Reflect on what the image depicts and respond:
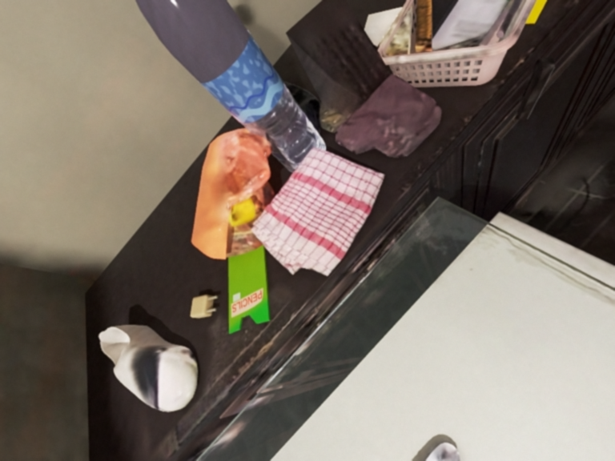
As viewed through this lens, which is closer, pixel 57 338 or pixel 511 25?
pixel 511 25

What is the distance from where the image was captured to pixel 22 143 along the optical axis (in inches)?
18.83

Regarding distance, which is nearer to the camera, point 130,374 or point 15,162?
point 130,374

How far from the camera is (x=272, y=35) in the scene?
607 mm

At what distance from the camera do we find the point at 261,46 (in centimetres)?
60.6

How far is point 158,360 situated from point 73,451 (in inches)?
11.01

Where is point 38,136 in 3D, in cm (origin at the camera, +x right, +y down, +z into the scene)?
(-53.5, -18.8, 48.5)

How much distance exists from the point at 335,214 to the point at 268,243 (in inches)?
3.98

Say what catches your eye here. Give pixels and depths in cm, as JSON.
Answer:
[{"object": "white shoe", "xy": [162, 383], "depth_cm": 33.6}, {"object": "orange plastic bag", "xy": [230, 182], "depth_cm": 33.7}, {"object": "red checked cloth", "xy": [319, 182], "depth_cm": 33.5}, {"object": "water bottle", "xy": [229, 62], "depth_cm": 24.7}, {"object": "dark purple rag", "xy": [399, 121], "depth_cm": 31.1}, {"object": "green carton", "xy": [255, 302], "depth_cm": 34.8}]

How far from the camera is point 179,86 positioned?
56.4cm

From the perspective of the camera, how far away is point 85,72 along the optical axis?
1.541 feet

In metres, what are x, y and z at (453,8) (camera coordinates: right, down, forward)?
(0.187, -0.284, 0.311)

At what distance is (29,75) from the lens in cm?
43.5

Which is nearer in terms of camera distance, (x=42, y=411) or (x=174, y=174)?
(x=42, y=411)

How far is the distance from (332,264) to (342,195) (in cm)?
9.2

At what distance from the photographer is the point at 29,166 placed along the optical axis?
50.3 centimetres

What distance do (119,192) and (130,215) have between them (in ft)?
0.243

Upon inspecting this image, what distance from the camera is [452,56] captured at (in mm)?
278
